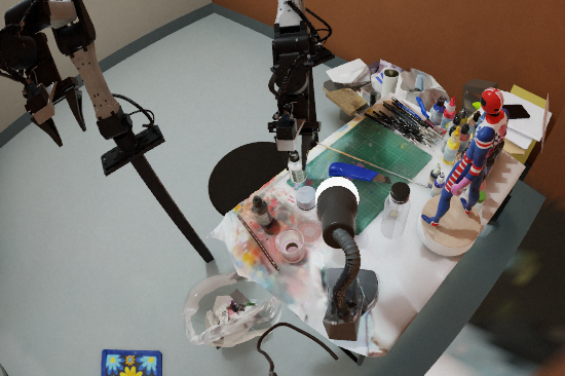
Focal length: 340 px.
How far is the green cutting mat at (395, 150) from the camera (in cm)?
89.0
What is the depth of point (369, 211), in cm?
73.3
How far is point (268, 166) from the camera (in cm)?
123.4
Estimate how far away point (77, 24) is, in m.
0.594
